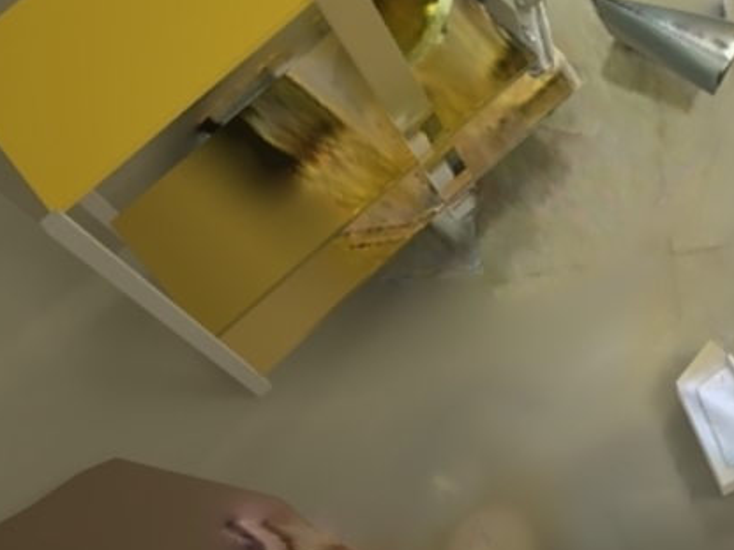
[request] How far away does the point at 704,422 sit from the point where this was shot? (in cm) Answer in JSON.
[reply] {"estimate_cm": 292}
[request] What distance separates the point at 708,431 from the camera? (in cm) Answer in JSON.
[reply] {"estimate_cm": 291}
[request] Checking: how far is the point at 713,460 from the point at 703,365? (in cm) Answer in JSON.
[reply] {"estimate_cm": 21}
[request] Not the pixel distance, the real one: how far is the point at 727,441 from the point at 704,351? (in cm) Answer in JSON.
[reply] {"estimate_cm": 21}
[request] In this picture, how far from the camera is the point at 727,441? (in cm) Answer in JSON.
[reply] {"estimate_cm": 287}
[request] Give the depth of the point at 703,365 relative to the camera. (in cm) Answer in JSON.
[reply] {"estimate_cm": 296}
[request] distance camera the point at 713,460
(in cm) Answer in JSON.
[reply] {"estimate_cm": 289}
